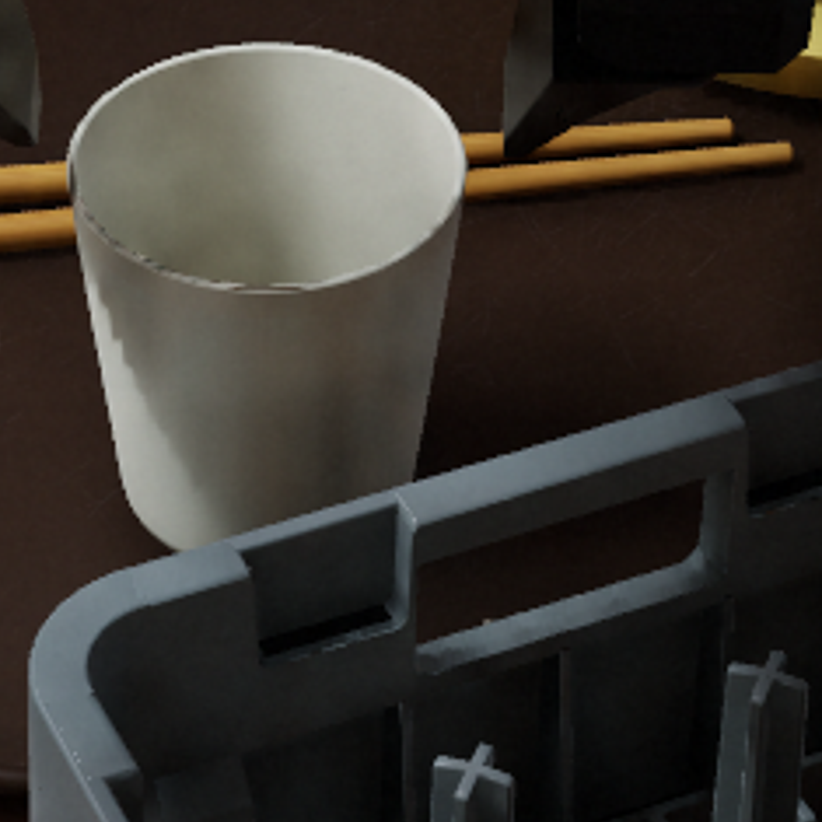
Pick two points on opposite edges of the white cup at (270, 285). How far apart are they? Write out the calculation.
Actual size ≈ 7.0 cm
Endpoints: (91, 320), (454, 251)
Size in the image = √((454 - 91)² + (320 - 251)²) = 369 px
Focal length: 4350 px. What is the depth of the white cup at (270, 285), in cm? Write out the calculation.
Distance = focal length × actual size / size in the image = 4350 × 7.0 / 369 = 82.5 cm
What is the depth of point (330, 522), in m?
0.728
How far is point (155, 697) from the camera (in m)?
0.727
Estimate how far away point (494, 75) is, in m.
0.982
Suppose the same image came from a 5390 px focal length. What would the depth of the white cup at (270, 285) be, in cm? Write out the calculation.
Distance = focal length × actual size / size in the image = 5390 × 7.0 / 369 = 102.2 cm
